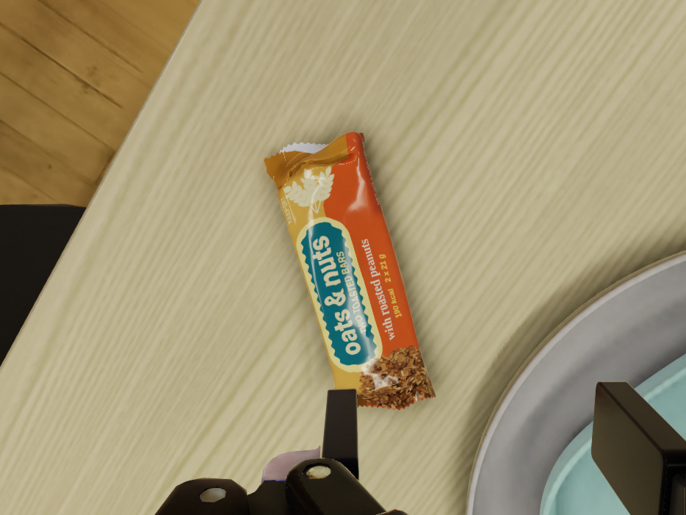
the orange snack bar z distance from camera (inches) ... 11
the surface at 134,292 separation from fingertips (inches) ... 7
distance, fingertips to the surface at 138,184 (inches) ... 7
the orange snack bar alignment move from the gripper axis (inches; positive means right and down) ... (-1, -1)
